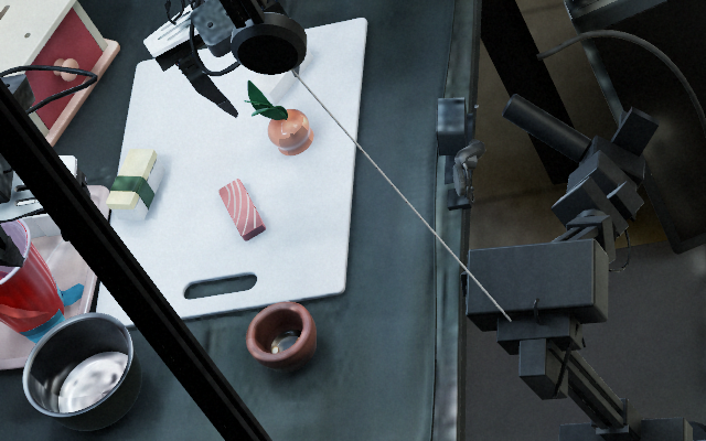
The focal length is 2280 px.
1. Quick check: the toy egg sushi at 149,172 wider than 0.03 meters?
yes
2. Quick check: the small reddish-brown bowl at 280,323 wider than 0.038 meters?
yes
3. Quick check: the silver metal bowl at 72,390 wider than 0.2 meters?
no
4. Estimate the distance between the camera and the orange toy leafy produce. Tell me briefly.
Looks like 2.35 meters.
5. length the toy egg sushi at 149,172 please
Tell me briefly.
Around 0.08 meters, longest side.
